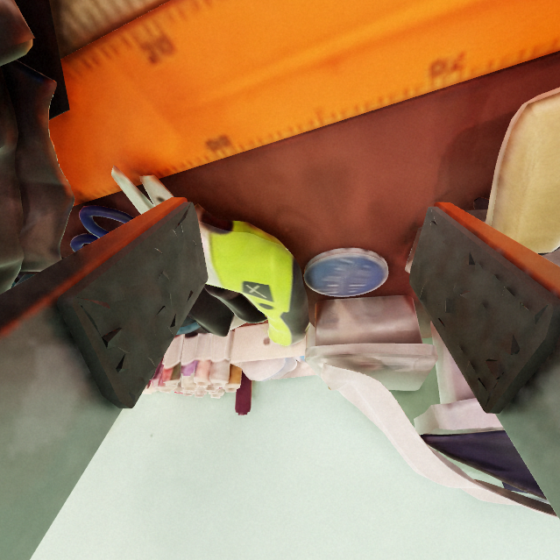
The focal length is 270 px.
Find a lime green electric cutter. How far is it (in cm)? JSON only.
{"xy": [259, 263], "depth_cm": 17.8}
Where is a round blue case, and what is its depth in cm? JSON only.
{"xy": [346, 264], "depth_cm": 21.5}
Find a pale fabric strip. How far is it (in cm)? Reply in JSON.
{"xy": [393, 421], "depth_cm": 21.8}
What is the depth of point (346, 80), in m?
0.107
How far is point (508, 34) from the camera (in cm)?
9.4
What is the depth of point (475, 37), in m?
0.095
